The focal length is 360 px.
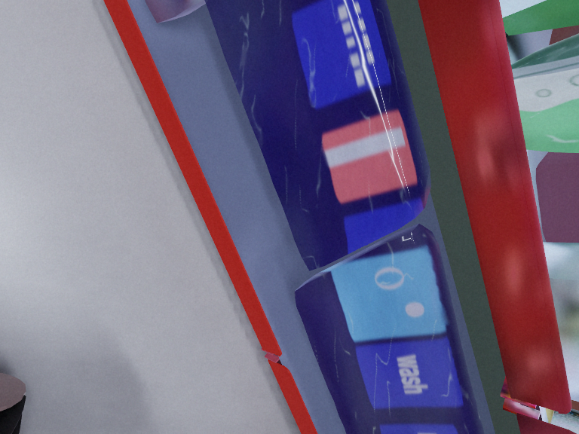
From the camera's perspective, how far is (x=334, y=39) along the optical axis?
1.122ft

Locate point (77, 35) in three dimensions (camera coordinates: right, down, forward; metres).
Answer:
(-0.284, -0.243, 0.457)

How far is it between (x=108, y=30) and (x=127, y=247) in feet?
1.01

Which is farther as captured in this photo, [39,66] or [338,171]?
[39,66]

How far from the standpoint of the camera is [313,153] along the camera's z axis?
1.259ft

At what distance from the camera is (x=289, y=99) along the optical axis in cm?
36.8

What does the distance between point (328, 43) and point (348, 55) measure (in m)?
0.02

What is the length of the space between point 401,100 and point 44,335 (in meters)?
0.49

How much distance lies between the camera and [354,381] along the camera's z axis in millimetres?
547

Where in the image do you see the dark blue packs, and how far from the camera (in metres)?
(341, 192), 0.395 metres

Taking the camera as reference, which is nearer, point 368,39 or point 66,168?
point 368,39

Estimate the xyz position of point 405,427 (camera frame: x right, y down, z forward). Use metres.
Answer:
(0.174, 0.321, 0.565)

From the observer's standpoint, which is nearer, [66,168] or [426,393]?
[66,168]

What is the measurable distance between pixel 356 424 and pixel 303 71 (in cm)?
52.6

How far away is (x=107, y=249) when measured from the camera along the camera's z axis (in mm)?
475

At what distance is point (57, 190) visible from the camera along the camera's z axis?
43.5 cm

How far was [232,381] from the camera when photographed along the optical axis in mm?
610

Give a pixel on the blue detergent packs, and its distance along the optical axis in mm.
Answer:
(387,372), 533 mm

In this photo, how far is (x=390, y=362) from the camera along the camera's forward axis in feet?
1.72
